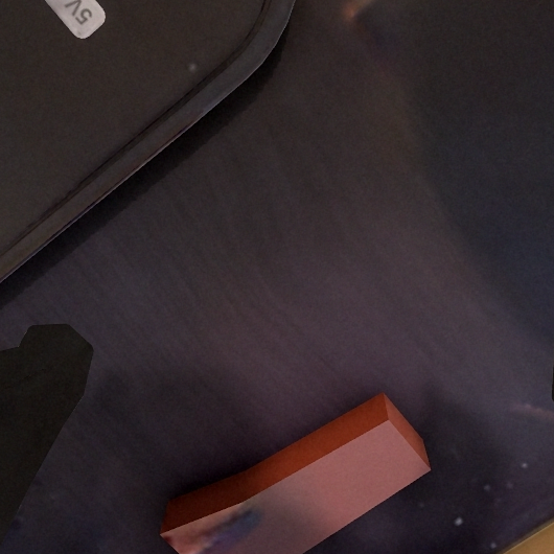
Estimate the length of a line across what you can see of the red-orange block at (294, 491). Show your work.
Physical span ~ 2.6 cm
Edges: (271, 455), (324, 538)
Apparent span = sqrt((324 - 271)**2 + (538 - 455)**2) = 98 px
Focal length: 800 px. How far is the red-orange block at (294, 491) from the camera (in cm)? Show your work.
Depth = focal length * physical span / apparent span = 800 * 2.6 / 98 = 21.2 cm
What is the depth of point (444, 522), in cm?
22.8
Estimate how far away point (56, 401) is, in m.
0.117
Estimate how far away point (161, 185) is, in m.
0.196
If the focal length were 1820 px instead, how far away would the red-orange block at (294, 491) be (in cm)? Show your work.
Depth = focal length * physical span / apparent span = 1820 * 2.6 / 98 = 48.3 cm
